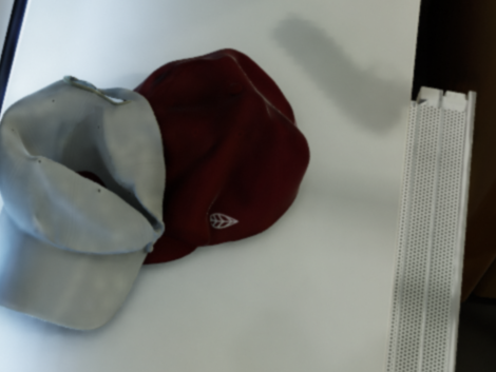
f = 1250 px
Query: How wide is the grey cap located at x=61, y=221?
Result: 0.16 m
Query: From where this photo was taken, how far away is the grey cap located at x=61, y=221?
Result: 1.21 m
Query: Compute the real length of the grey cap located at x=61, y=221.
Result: 0.25 m
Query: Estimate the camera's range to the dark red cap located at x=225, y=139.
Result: 1.21 m
